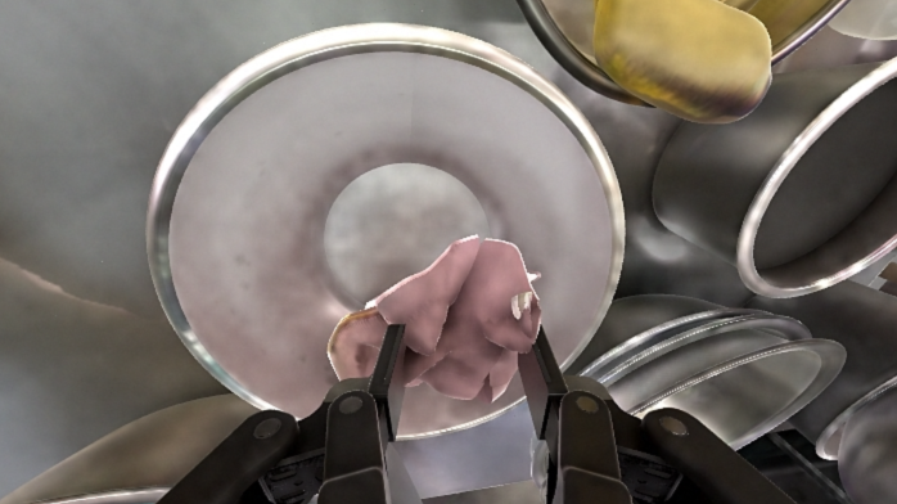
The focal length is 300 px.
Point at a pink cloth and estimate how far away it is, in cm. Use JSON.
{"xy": [473, 327], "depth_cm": 12.6}
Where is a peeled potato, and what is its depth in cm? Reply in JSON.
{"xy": [638, 12], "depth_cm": 9.9}
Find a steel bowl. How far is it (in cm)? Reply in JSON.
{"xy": [686, 333], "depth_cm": 18.1}
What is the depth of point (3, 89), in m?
0.15
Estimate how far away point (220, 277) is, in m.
0.16
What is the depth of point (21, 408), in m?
0.24
